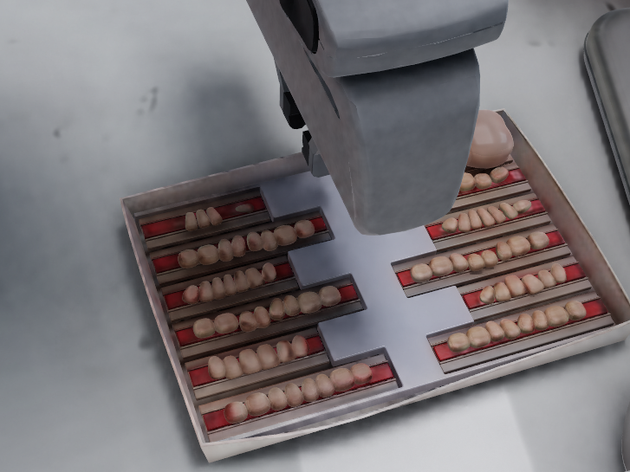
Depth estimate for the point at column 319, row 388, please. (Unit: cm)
42 centimetres
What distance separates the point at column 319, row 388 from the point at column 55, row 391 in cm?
11 centimetres
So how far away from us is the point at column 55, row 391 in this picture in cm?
42 centimetres
